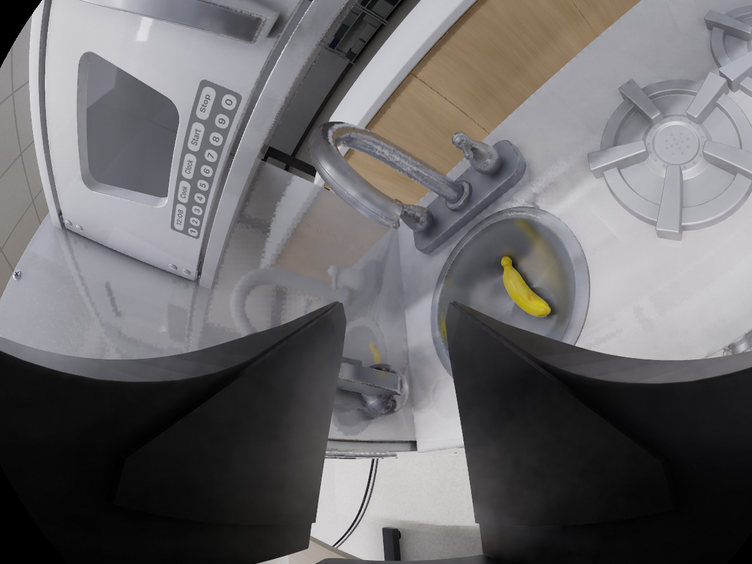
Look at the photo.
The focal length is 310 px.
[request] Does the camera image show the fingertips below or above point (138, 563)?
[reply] above
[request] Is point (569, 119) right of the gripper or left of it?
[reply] right
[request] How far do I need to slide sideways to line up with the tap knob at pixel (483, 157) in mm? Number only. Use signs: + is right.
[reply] +78
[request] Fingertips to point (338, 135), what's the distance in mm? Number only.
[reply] 151
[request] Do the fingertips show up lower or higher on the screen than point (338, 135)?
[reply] lower
